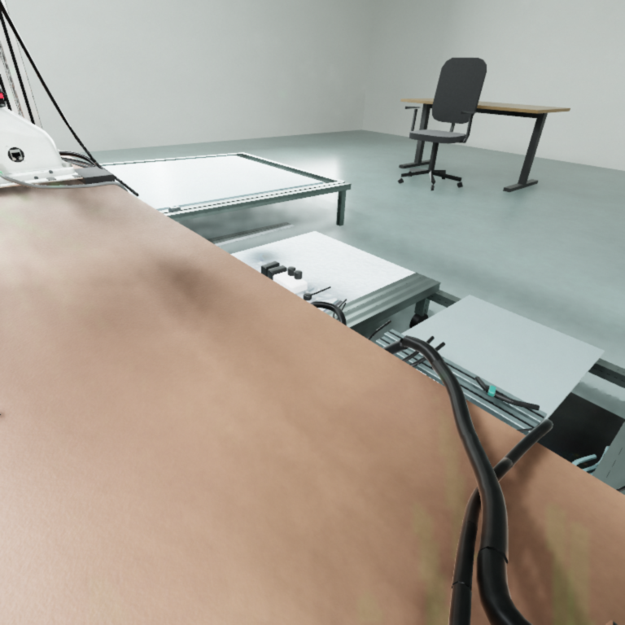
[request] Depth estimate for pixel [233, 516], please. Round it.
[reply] 19 cm.
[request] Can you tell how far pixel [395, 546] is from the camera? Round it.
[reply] 18 cm.
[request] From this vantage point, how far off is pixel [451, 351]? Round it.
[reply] 117 cm.
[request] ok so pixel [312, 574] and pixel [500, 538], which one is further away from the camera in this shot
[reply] Pixel [312, 574].
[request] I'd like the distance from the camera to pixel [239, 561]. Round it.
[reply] 18 cm.
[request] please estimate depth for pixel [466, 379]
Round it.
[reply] 101 cm.
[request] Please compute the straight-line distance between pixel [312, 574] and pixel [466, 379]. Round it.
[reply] 93 cm.
